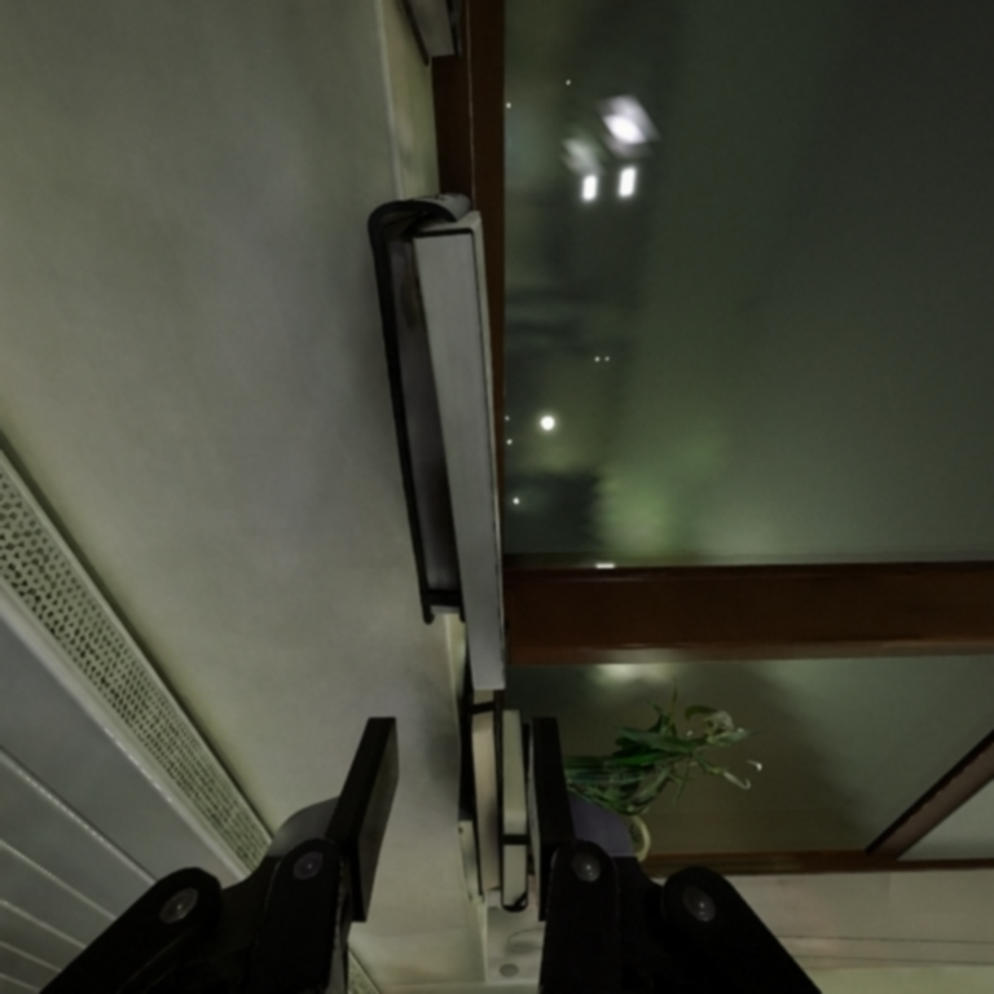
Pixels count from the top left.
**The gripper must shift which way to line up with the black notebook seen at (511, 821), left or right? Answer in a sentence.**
With respect to the fingers, the black notebook seen at (511, 821) is located on the right.

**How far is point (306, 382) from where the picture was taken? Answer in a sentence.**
From the look of it, point (306, 382) is 187 millimeters from the camera.

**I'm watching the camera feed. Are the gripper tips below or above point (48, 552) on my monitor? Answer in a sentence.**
The gripper tips appear below point (48, 552) in the picture.

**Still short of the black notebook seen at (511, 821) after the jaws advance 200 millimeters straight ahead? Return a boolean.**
False

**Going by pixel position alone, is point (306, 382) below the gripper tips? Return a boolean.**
False.

